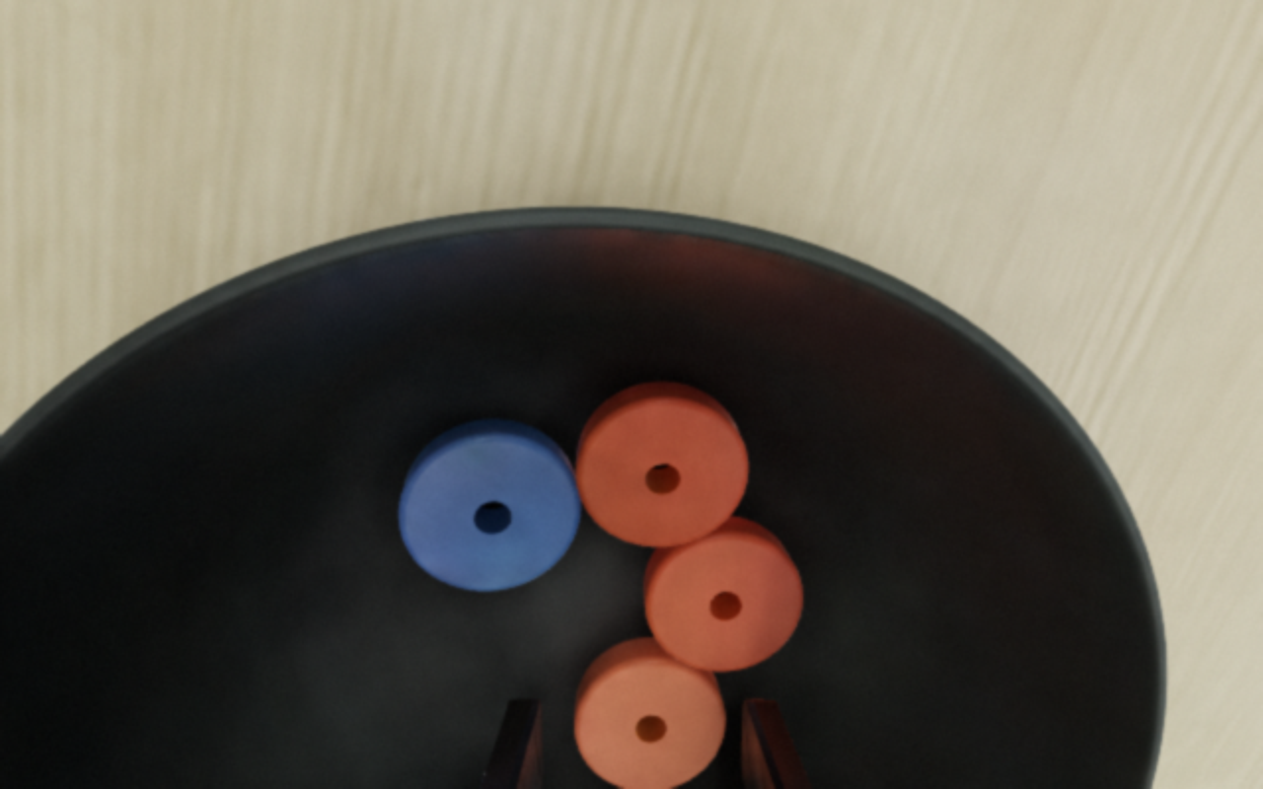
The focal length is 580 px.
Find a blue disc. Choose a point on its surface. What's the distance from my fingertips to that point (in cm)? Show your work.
Where the fingertips would meet: pixel (642, 722), depth: about 14.0 cm
Blue disc: pixel (543, 525), depth: about 12.3 cm
Ahead = object depth - fingertip depth = 12.3 - 14.0 = -1.7 cm
Right of the fingertips: about -2.1 cm
Down from the fingertips: about -5.1 cm
Straight-line distance = sqrt(ahead^2 + right^2 + down^2) = sqrt((-1.7)^2 + (-2.1)^2 + (-5.1)^2) = 5.8 cm
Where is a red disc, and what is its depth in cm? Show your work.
Pixel: (754, 586)
Opposite edges: (651, 629), (794, 567)
Span in pixels = sqrt((794 - 651)^2 + (629 - 567)^2) = 156 px
Real span: about 3.6 cm
Depth = focal length * real span / span in pixels = 580 * 3.6 / 156 = 13.4 cm
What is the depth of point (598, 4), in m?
0.112
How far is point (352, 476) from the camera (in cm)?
12.1
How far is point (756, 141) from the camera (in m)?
0.122
